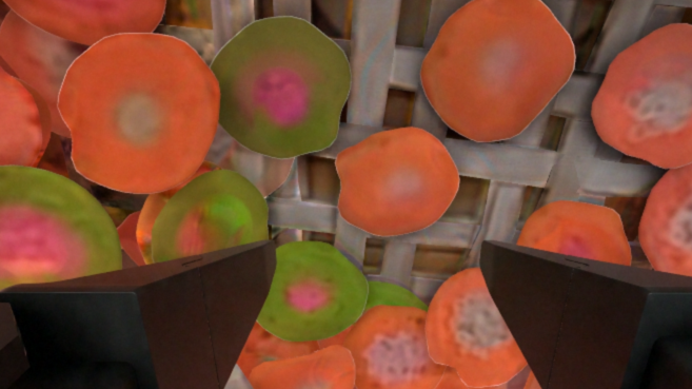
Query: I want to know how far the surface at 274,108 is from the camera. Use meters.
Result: Looks like 0.182 m.
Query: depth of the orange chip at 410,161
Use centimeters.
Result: Estimated at 19.4 cm.
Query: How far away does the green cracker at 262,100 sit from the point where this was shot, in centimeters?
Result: It's roughly 18.1 cm from the lens.
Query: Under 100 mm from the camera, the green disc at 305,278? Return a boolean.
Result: false
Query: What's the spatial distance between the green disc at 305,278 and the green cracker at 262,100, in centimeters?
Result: ~9.6 cm
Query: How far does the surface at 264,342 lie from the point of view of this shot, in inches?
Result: Estimated at 9.0 in.
